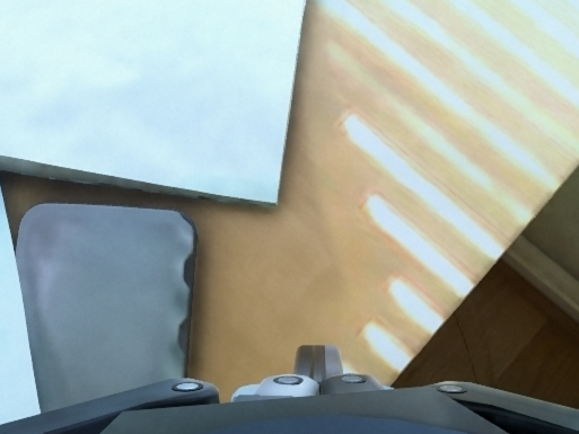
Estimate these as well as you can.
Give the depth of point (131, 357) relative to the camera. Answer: The depth is 27 cm.
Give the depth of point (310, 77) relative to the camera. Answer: The depth is 30 cm.
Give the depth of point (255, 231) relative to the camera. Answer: The depth is 28 cm.
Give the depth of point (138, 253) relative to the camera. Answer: The depth is 27 cm.
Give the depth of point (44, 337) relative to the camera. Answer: The depth is 27 cm.
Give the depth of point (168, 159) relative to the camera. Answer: The depth is 28 cm.
